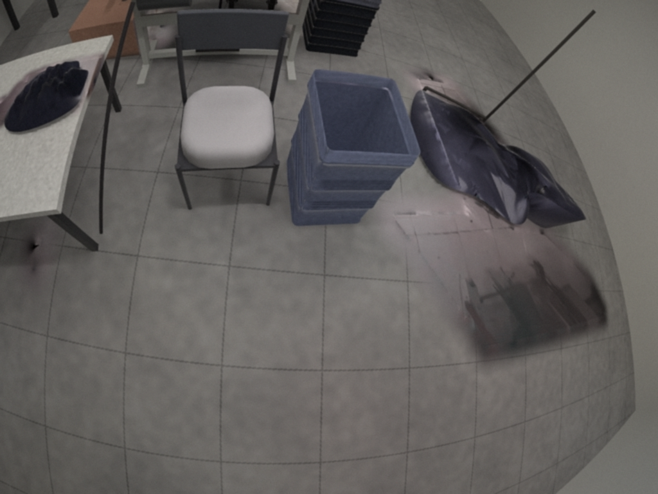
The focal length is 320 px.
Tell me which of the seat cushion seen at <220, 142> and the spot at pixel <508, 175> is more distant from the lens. the spot at pixel <508, 175>
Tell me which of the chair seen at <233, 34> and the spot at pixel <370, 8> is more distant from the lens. the spot at pixel <370, 8>
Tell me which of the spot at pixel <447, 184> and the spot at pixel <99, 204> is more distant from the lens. the spot at pixel <447, 184>
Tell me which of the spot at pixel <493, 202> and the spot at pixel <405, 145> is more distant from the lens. the spot at pixel <493, 202>
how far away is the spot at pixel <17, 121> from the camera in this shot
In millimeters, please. about 770 millimetres
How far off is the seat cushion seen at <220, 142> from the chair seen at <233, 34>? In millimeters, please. about 408 millimetres
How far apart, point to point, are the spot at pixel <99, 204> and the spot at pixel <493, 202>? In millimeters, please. about 2260 millimetres
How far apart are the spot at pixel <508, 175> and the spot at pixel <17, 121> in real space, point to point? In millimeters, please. about 2696 millimetres
